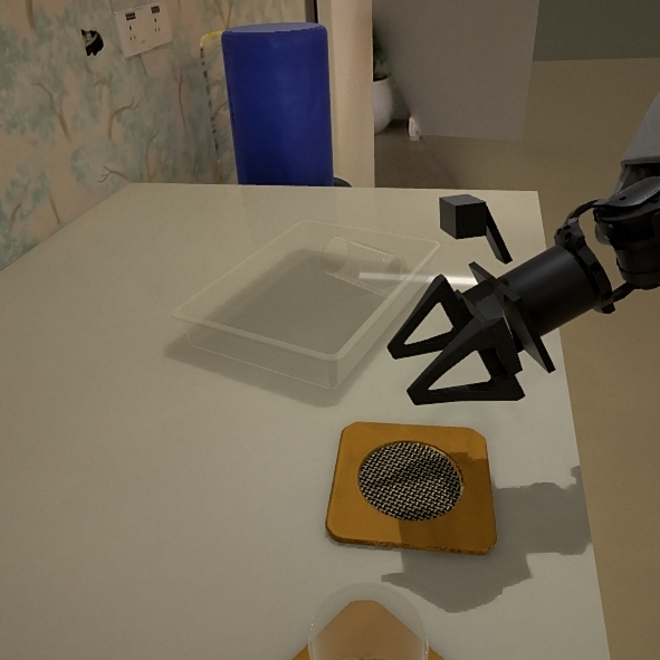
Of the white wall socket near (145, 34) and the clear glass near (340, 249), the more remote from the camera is the white wall socket.
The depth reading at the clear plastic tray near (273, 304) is 829 millimeters.
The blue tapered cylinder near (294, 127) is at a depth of 1408 millimeters.
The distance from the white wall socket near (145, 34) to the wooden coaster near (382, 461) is 1225 millimeters.
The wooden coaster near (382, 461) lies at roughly 560 millimeters from the camera.
